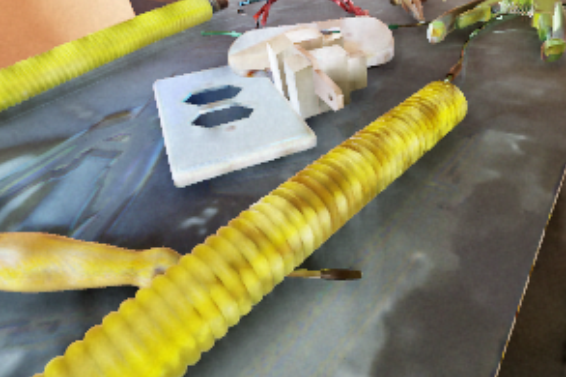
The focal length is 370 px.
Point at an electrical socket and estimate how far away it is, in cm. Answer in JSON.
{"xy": [304, 72], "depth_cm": 19.6}
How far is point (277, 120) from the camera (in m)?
0.199
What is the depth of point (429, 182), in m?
0.160
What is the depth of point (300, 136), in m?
0.186
